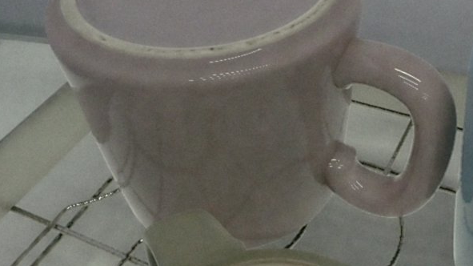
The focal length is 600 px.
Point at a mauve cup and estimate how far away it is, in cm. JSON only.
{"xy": [151, 44], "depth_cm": 17.5}
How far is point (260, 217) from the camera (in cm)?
21.4
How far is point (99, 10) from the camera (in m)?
0.190
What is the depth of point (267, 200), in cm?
20.8
